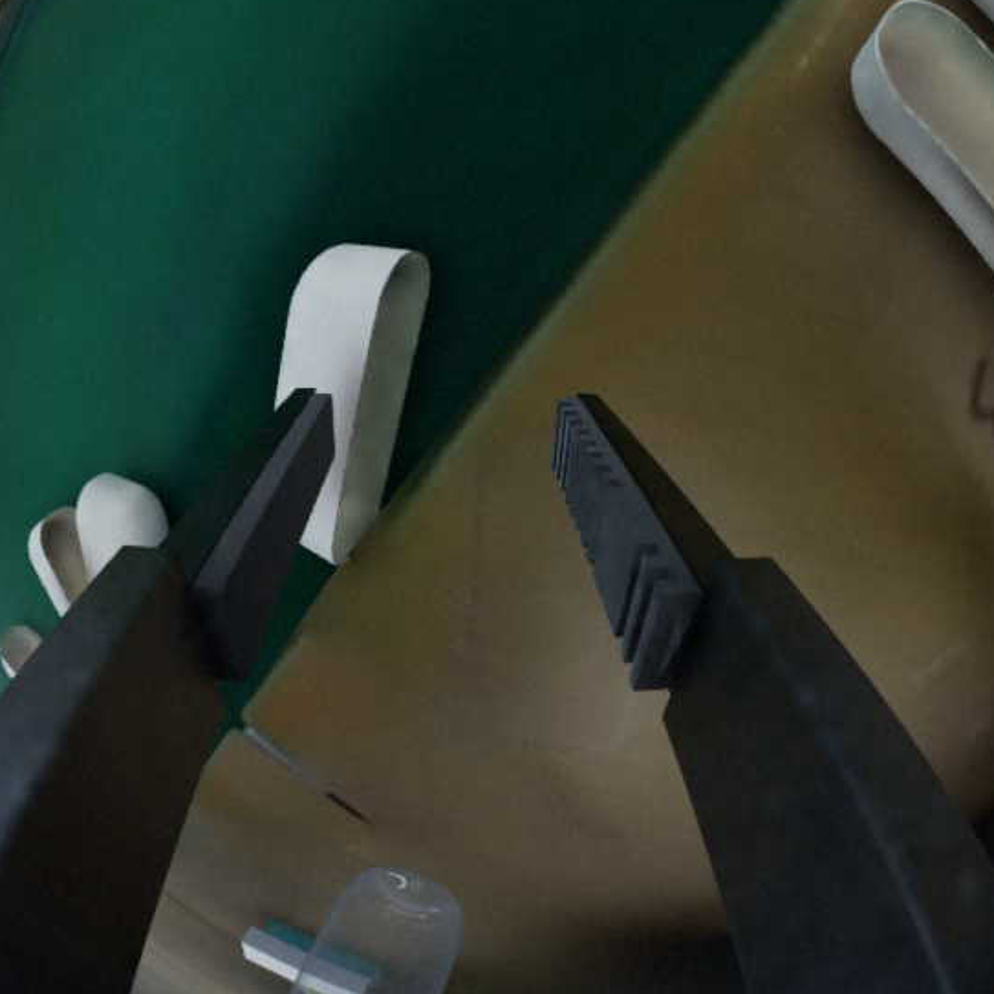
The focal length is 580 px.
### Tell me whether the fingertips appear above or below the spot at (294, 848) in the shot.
In the shot, the fingertips are above the spot at (294, 848).

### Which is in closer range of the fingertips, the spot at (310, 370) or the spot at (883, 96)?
It would be the spot at (310, 370).

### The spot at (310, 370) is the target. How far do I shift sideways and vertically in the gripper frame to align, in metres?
It's 0.041 metres to the left and 0.011 metres down in the gripper's frame.

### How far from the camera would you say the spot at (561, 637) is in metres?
It's roughly 0.192 metres from the lens.

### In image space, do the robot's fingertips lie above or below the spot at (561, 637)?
The robot's fingertips appear above the spot at (561, 637) in the photo.

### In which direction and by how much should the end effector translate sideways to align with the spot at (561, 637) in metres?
Just about 0.041 metres to the right.

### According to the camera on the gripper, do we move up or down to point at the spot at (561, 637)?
Down, toward the spot at (561, 637).

